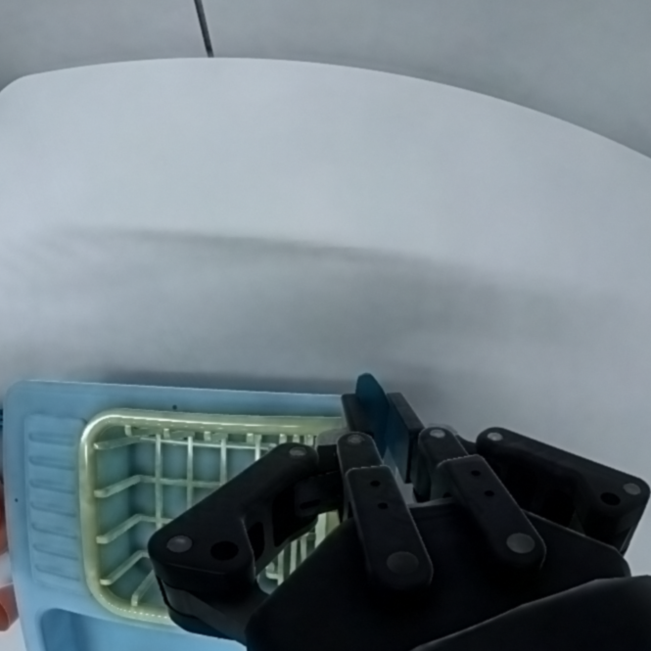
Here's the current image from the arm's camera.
In three-dimensional space, how far apart are the spot at pixel (139, 197) and the spot at pixel (609, 413)? Measure in inches. Tell me briefly.
Answer: About 21 inches apart.
Estimate, in the real 3D scene, the distance from the spot at pixel (549, 178) to the yellow green dish rack @ (91, 544). Measure in inches. Tell me briefly.
Answer: Approximately 21 inches.
Looking at this photo, what's the depth of the yellow green dish rack @ (91, 544)? Measure in inches. Tell me briefly.
Answer: 8 inches, roughly.
How far does the camera sit from the spot at pixel (139, 197)? Measure in inches. Answer in a sentence.
Answer: I'd say 14 inches.
depth of the spot at pixel (55, 145)
Measure in inches. Tell me briefly.
Answer: 14 inches.
